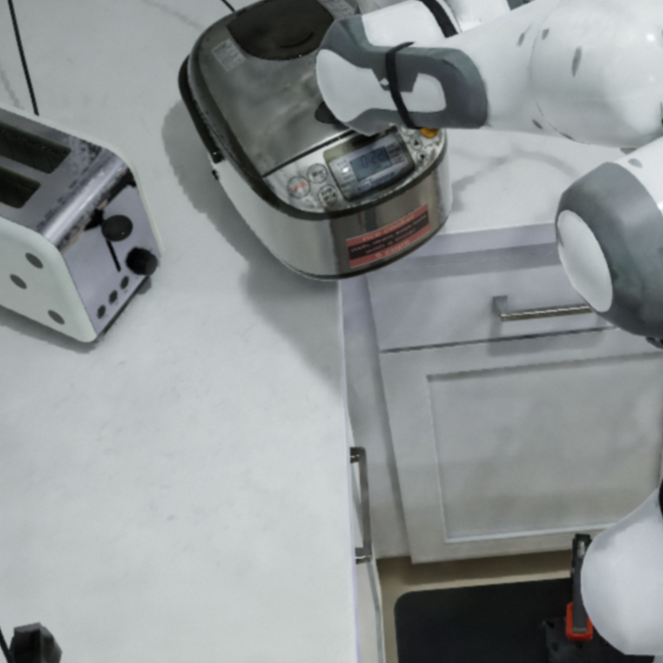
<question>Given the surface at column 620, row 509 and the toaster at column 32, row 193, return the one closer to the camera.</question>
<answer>The toaster at column 32, row 193</answer>
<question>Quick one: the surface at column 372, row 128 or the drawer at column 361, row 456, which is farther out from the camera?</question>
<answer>The drawer at column 361, row 456</answer>
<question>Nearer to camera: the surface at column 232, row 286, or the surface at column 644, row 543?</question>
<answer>The surface at column 644, row 543</answer>
